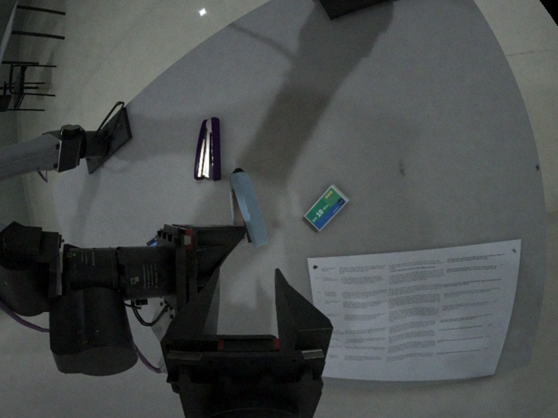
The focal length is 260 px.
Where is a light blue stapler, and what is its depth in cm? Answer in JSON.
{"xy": [239, 200], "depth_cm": 29.5}
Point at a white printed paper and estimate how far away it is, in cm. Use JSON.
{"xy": [391, 324], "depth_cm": 28.9}
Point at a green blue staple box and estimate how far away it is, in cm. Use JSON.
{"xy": [317, 213], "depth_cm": 30.4}
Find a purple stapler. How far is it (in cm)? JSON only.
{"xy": [206, 162], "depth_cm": 37.2}
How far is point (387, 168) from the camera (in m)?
0.260
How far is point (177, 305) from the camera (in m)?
0.248
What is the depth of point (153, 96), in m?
0.419
